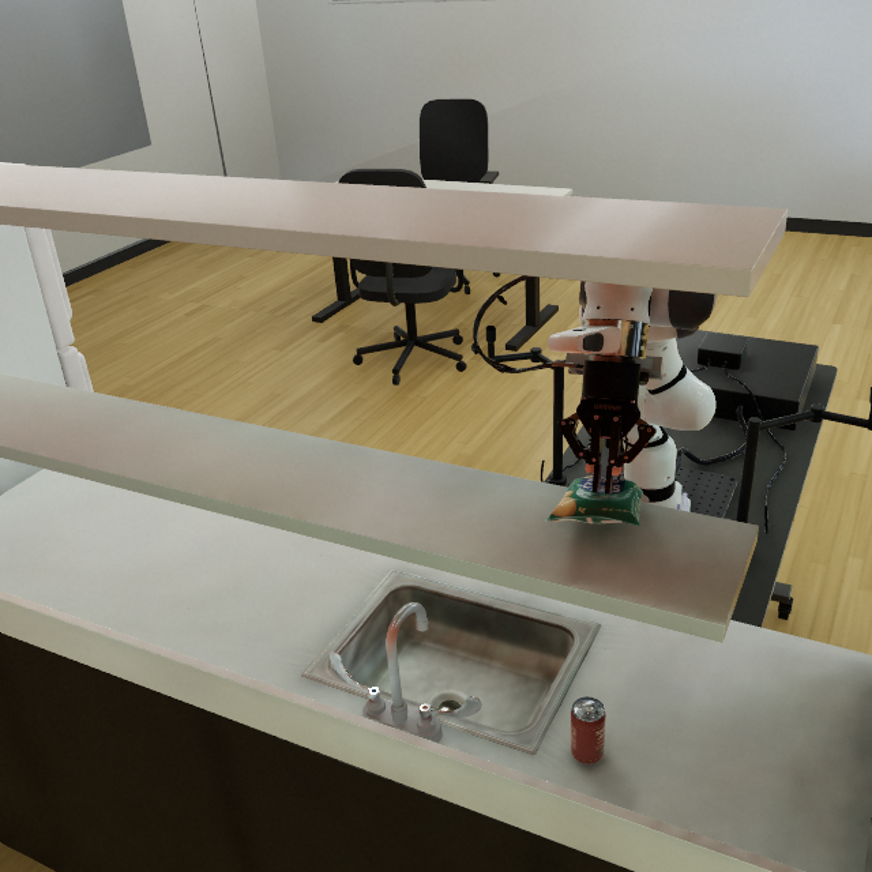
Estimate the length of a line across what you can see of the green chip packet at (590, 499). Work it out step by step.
True size: about 10.2 cm
Edges: (562, 498), (640, 501)
Apparent size = sqrt((640 - 562)^2 + (501 - 498)^2) = 78 px
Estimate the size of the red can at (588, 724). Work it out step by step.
True size: about 11.1 cm
Edges: (588, 697), (588, 764)
Apparent size = 764 - 697 = 67 px
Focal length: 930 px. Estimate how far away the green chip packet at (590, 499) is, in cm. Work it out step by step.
Depth = focal length * true size / apparent size = 930 * 10.2 / 78 = 121.6 cm
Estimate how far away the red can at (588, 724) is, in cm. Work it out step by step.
Depth = focal length * true size / apparent size = 930 * 11.1 / 67 = 154.1 cm
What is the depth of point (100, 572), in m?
2.13
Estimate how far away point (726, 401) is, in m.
2.54
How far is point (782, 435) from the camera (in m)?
2.49
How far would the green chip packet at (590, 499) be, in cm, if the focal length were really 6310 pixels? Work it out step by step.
Depth = focal length * true size / apparent size = 6310 * 10.2 / 78 = 825.2 cm
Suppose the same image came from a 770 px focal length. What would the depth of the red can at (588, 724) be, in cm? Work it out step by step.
Depth = focal length * true size / apparent size = 770 * 11.1 / 67 = 127.6 cm
